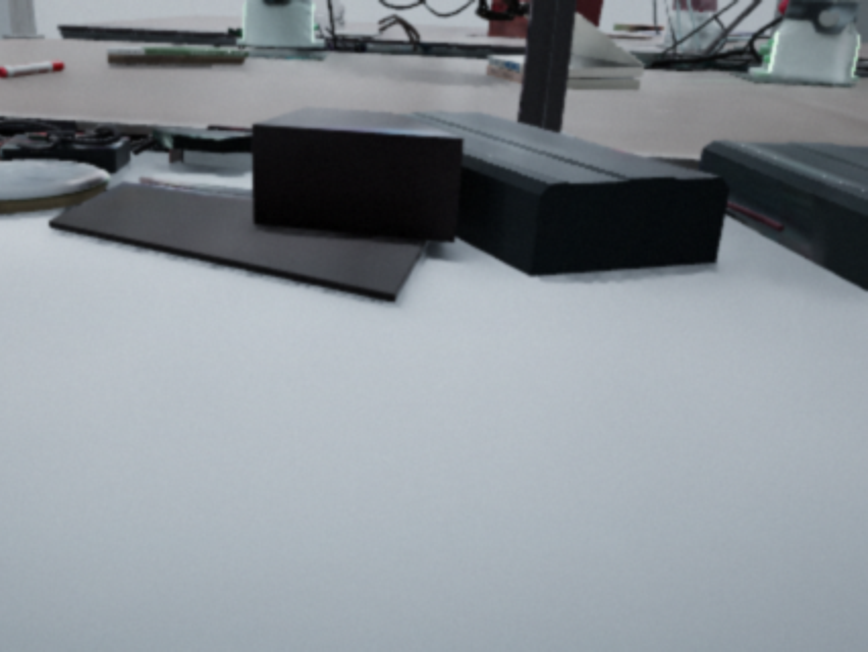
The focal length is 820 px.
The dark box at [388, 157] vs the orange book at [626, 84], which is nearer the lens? dark box
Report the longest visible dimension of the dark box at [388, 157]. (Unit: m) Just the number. 0.13
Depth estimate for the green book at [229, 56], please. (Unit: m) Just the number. 1.42
